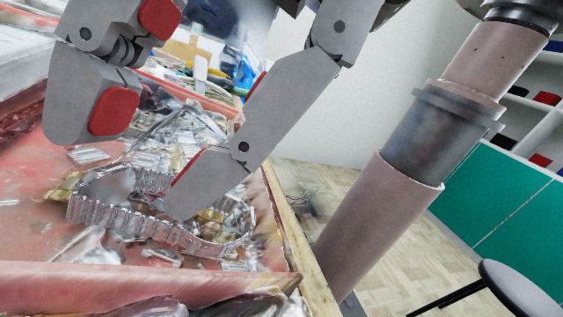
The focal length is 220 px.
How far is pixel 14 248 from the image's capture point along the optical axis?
0.105 m

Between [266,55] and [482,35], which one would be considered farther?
[266,55]

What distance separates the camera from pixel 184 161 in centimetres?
22.0

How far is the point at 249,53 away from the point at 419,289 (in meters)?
1.625

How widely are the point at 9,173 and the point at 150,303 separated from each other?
0.122 meters

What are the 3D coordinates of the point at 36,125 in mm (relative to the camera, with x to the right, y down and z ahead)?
(-193, -26, 173)

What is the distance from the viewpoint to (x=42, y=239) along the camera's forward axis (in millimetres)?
114

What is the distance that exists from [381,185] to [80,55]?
0.478m

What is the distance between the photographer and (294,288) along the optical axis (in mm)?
147

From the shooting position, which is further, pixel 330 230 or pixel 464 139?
pixel 330 230

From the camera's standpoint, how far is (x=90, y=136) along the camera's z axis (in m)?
0.123

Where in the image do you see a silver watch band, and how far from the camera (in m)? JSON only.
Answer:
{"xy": [90, 187], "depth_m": 0.116}

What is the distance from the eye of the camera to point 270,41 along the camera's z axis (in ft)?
5.072

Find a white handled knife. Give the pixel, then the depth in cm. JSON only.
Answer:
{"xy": [200, 66], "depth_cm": 41.1}

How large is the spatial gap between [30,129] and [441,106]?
50.9cm

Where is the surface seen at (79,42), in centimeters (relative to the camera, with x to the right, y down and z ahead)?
(-9.8, -5.6, 10.6)

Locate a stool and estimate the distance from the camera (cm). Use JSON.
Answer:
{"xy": [505, 286], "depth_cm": 88.0}

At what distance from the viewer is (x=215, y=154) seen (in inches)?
4.69

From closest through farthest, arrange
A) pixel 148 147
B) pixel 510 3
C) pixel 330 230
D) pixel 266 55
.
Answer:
pixel 148 147 < pixel 510 3 < pixel 330 230 < pixel 266 55

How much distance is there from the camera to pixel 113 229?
12.2 cm
